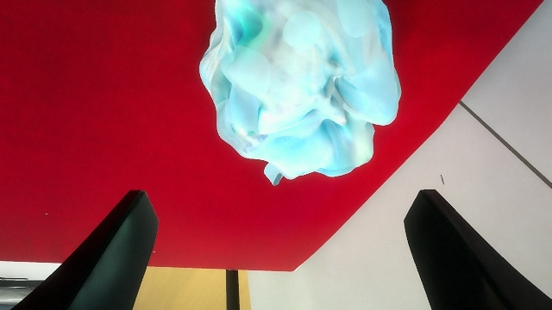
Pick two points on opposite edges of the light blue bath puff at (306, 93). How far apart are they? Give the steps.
True size ≈ 12.9 cm
Endpoints: (209, 93), (401, 93)
Apparent size = 401 − 209 = 192 px
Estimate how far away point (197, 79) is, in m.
0.26
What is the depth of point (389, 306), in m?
0.39
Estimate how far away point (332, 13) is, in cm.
14.9
